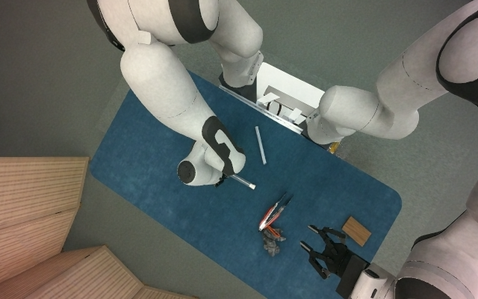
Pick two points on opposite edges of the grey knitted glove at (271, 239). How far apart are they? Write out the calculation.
Physical size ~ 11.3 cm
Edge pixels: (266, 249), (277, 228)
Apparent size = sqrt((277 - 266)**2 + (249 - 228)**2) = 24 px
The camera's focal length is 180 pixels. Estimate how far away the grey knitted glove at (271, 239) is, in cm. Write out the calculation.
Distance = focal length * physical size / apparent size = 180 * 11.3 / 24 = 84.8 cm
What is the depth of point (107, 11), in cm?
27.6
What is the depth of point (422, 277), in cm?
31.5
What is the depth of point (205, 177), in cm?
57.2
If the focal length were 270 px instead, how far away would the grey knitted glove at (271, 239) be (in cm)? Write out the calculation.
Distance = focal length * physical size / apparent size = 270 * 11.3 / 24 = 127.1 cm
